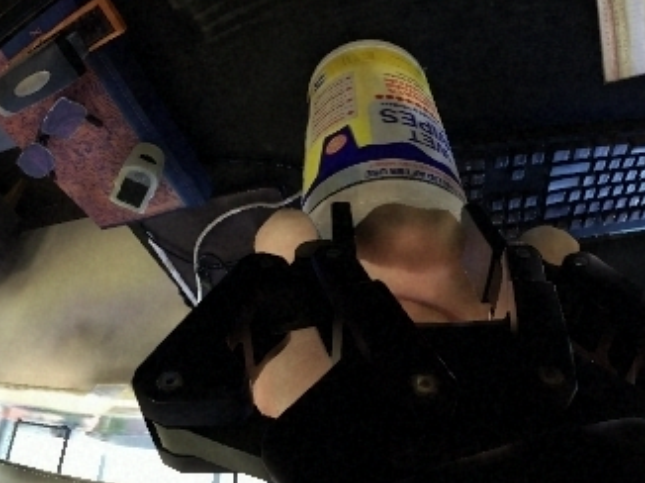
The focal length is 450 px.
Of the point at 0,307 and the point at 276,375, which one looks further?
the point at 0,307

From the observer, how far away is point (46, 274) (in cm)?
127.2

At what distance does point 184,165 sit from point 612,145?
429mm

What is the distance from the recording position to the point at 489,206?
451mm

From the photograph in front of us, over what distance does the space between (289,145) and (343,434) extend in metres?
0.39

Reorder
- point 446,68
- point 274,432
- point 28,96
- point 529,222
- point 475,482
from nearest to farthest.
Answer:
1. point 475,482
2. point 274,432
3. point 28,96
4. point 446,68
5. point 529,222

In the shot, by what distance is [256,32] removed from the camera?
13.62 inches

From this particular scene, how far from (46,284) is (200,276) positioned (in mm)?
991

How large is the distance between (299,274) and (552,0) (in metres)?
0.35

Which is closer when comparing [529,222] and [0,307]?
[529,222]

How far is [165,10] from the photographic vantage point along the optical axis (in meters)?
0.33

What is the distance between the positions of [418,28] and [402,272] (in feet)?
0.87

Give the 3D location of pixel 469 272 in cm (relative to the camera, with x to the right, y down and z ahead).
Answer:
(5.3, 1.2, 15.6)

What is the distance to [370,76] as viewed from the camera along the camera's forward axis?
11.91 inches

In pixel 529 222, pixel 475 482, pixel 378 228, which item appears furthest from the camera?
pixel 529 222

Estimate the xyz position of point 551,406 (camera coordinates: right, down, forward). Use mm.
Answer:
(42, 31, 71)

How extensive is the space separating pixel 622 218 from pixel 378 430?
51.7cm

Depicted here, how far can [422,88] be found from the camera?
12.46 inches

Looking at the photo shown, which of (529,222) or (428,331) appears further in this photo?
(529,222)

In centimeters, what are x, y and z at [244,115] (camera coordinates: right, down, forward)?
(-7.5, -12.0, 41.1)

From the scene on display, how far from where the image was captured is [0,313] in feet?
3.95

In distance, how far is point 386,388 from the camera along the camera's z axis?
0.259 ft

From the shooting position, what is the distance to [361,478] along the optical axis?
6.5cm
